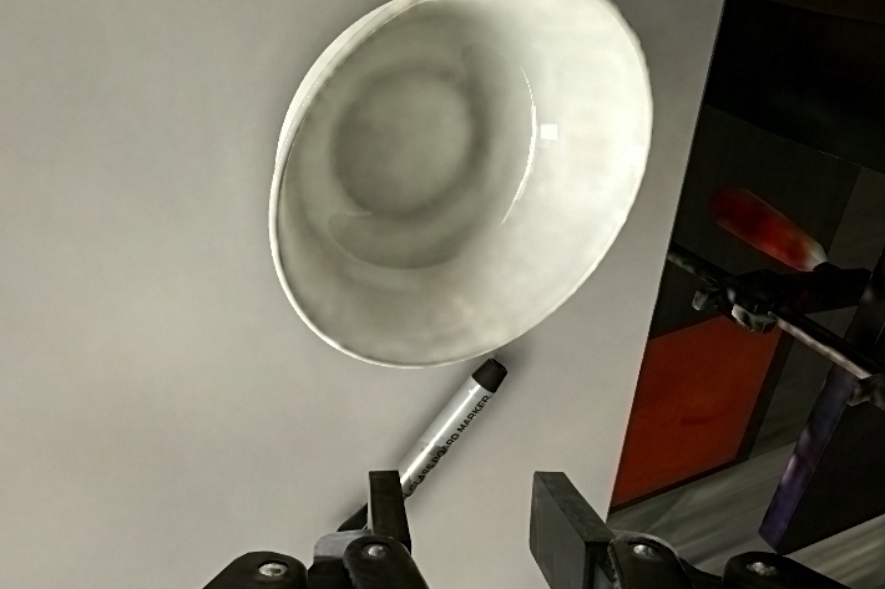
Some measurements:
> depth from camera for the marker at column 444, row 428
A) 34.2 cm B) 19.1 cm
A
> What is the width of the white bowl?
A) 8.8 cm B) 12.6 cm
B
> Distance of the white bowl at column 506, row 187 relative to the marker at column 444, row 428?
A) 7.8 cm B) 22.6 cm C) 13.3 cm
C
